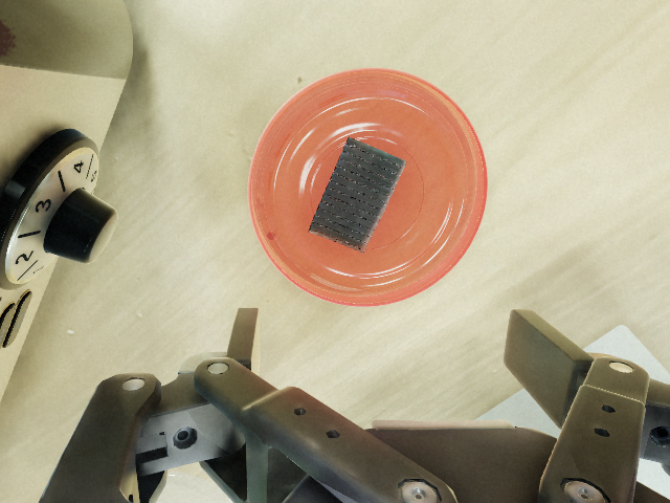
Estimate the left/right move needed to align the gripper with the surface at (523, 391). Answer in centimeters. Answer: right 7.7
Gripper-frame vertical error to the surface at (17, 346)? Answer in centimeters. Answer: down 1.7
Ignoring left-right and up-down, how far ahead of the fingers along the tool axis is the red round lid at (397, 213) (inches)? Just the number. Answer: 0.8
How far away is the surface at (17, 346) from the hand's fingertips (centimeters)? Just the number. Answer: 14.5
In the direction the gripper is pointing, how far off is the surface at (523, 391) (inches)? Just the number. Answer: 1.1
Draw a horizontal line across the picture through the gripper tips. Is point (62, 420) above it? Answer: no
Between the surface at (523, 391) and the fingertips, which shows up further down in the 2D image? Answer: the surface at (523, 391)
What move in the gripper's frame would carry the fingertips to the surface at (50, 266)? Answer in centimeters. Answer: left 12.5, then up 1.7, then forward 1.4
